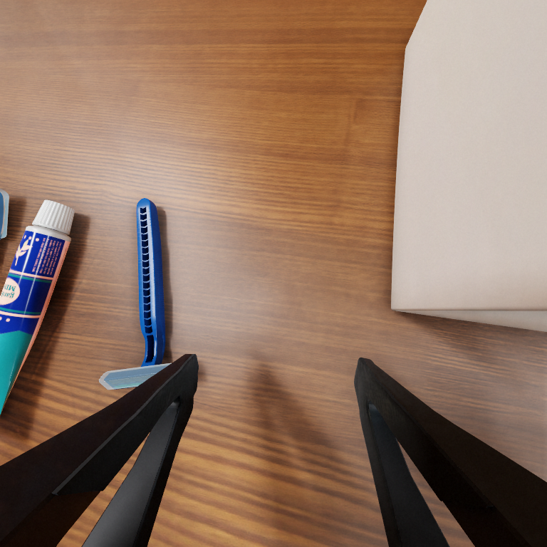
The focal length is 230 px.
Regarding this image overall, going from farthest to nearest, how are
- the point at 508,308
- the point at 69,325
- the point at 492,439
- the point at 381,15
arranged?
1. the point at 381,15
2. the point at 69,325
3. the point at 492,439
4. the point at 508,308

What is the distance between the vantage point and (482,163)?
7.8cm

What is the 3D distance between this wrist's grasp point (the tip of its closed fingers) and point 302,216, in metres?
0.095

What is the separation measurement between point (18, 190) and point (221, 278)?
16.9cm

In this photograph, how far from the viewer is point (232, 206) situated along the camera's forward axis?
15.6cm

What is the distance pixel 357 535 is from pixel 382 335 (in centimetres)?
10.3

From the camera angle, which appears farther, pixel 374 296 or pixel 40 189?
pixel 40 189

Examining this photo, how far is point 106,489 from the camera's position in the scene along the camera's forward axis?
5.24 inches

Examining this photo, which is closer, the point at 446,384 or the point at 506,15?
the point at 506,15

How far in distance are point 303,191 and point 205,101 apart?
0.336ft

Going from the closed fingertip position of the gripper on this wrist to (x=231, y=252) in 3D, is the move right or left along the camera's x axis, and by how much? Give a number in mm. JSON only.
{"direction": "left", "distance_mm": 28}

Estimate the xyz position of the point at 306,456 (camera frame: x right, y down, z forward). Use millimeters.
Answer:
(18, 101, 128)

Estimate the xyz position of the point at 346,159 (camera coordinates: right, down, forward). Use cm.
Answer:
(4.9, -7.6, 15.5)

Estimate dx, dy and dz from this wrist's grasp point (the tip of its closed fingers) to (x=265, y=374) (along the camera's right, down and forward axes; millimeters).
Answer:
(-6, 19, 38)

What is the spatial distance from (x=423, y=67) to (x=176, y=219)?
171 mm

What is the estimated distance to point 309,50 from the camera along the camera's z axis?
0.562 ft

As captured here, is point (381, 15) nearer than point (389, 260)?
No

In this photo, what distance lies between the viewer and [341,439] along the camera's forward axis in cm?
12.8

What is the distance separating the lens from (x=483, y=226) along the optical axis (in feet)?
0.246

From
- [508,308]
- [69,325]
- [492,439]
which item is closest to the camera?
[508,308]

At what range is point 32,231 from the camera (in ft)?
0.458

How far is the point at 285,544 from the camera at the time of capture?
4.81 inches

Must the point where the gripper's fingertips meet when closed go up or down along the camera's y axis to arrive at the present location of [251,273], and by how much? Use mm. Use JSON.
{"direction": "up", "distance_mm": 40}

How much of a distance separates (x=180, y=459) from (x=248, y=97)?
0.785 ft

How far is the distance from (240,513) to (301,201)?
183 mm

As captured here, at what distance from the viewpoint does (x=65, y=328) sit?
15.1 centimetres

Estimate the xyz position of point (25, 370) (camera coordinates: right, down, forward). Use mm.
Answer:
(-158, 62, 148)
